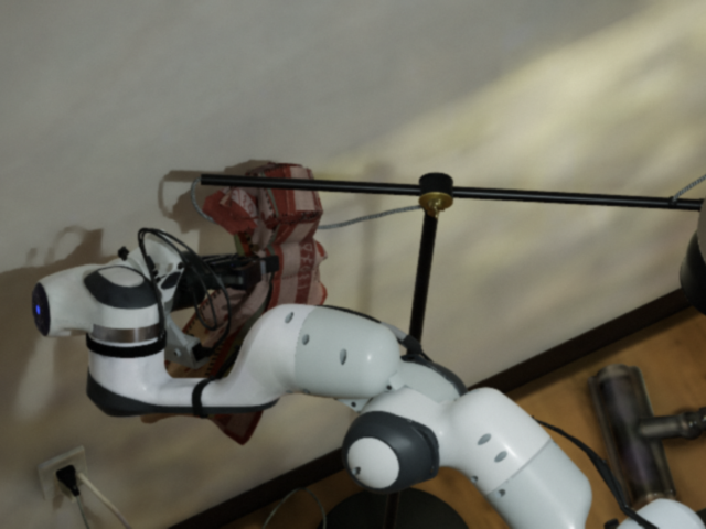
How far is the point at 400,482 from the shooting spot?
13.383 ft

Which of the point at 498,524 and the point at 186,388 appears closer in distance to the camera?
the point at 186,388

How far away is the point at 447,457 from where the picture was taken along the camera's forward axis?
4098 mm

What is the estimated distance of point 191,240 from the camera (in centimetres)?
469.9

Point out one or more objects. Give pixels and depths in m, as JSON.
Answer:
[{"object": "stick vacuum", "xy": [626, 421], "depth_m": 5.552}, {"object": "black lamp stand", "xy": [436, 184], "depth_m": 4.394}]

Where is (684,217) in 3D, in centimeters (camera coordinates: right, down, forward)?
(53.0, -7.5, 542.4)

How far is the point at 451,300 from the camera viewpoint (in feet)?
17.245

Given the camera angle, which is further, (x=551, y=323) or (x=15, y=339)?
(x=551, y=323)

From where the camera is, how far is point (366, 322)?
162.90 inches

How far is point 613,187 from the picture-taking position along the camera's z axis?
17.097ft

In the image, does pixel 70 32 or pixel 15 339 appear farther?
pixel 15 339

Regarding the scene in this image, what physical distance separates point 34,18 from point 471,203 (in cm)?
112.5

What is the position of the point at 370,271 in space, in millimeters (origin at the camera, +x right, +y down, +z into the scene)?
(25, 11, 5041)

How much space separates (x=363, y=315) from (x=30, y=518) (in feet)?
3.653

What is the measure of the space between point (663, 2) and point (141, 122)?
0.849 metres

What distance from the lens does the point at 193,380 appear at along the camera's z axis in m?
4.270

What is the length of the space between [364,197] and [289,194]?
38.8cm

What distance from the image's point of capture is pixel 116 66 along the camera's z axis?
13.914 feet
